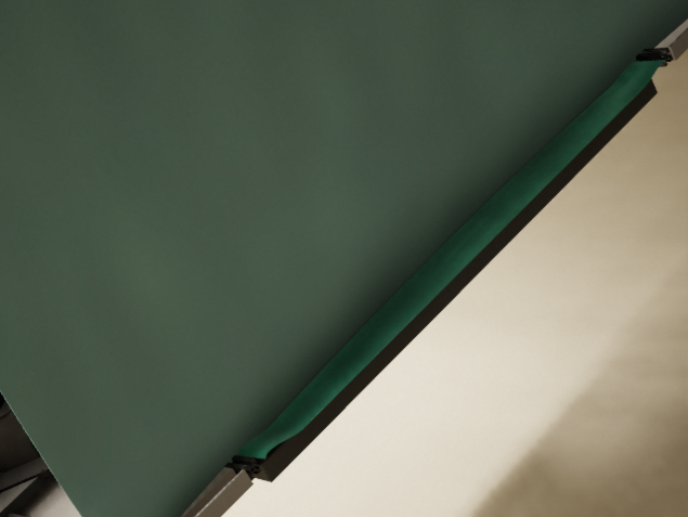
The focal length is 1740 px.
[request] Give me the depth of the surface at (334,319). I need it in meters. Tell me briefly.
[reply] The depth at the surface at (334,319) is 2.11 meters.
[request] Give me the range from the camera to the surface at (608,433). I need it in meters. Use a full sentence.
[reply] The surface at (608,433) appears at a camera distance of 3.05 meters.
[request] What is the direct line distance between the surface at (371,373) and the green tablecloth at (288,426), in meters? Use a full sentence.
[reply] Going straight from the surface at (371,373) to the green tablecloth at (288,426) covers 0.13 meters.
